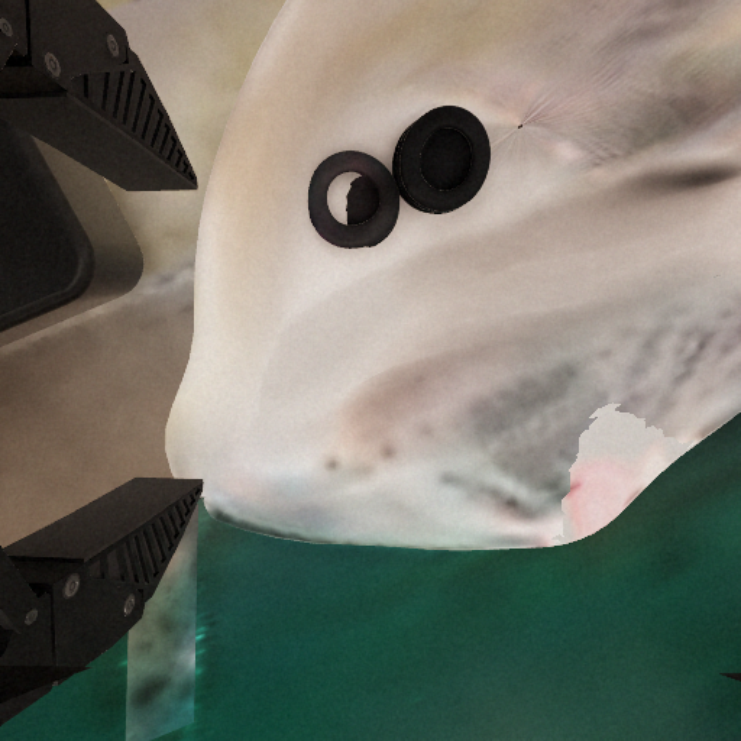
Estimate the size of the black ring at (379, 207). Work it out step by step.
Physical size ≈ 9.4 cm
Opposite edges: (353, 150), (353, 248)
Size in the image = 248 − 150 = 98 px
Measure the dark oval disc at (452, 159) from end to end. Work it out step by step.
Physical size ≈ 9.3 cm
Opposite edges: (396, 159), (490, 159)
Size in the image = 490 − 396 = 94 px
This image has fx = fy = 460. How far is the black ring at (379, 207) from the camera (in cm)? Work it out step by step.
Depth = focal length × physical size ÷ size in the image = 460 × 9.4 ÷ 98 = 44.1 cm
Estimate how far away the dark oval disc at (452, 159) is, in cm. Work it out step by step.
Depth = focal length × physical size ÷ size in the image = 460 × 9.3 ÷ 94 = 45.5 cm
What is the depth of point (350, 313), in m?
0.492
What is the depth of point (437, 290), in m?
0.485
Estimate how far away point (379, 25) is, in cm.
38.7
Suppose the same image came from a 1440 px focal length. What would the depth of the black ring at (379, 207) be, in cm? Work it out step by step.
Depth = focal length × physical size ÷ size in the image = 1440 × 9.4 ÷ 98 = 138.1 cm
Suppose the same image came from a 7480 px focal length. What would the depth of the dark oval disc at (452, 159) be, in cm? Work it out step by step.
Depth = focal length × physical size ÷ size in the image = 7480 × 9.3 ÷ 94 = 740.0 cm
